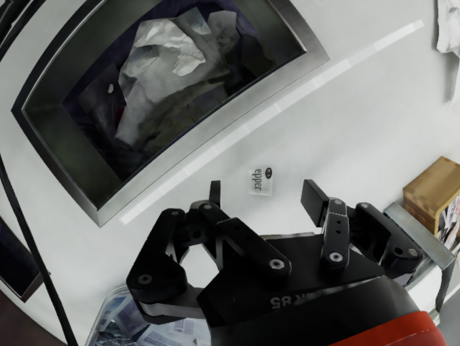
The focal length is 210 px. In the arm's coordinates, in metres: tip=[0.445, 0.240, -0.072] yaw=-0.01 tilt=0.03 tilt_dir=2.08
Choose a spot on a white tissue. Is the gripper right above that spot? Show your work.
White tissue: at (167, 32)
Going straight down, the gripper lands at: (257, 179)
Gap right in the picture ≈ -0.116 m
Gap up in the picture ≈ 0.185 m
Picture right, in the arm's axes = (cos(yaw), sin(yaw)) = (cos(-0.01), sin(-0.01)) = (1.000, -0.010)
Picture up, in the arm's axes = (-sin(yaw), cos(yaw)) = (0.010, 1.000)
Move = gap right × picture right + gap up × picture up = -0.116 × (1.000, -0.010) + 0.185 × (0.010, 1.000) = (-0.114, 0.186) m
New position = tip + move = (0.445, 0.240) + (-0.114, 0.186) = (0.331, 0.426) m
Distance to move = √((-0.114)² + 0.186²) = 0.218 m
Lined up (within 0.02 m)? 0.218 ≥ 0.02, so no
